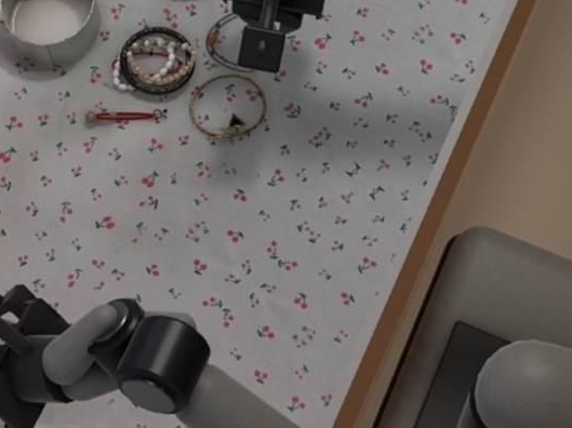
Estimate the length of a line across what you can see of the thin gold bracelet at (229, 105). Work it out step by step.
True span ≈ 8.1 cm
Endpoints: (189, 112), (265, 99)
Span in the image = √((265 − 189)² + (112 − 99)²) = 77 px
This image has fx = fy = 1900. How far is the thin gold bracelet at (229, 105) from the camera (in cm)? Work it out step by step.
Distance from the camera = focal length × true span / span in the image = 1900 × 8.1 / 77 = 199.9 cm
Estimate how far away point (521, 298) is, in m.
2.27
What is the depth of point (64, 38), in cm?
202.6
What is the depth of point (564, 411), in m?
1.38
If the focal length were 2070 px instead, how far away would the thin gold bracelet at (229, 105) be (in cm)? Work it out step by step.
Distance from the camera = focal length × true span / span in the image = 2070 × 8.1 / 77 = 217.8 cm
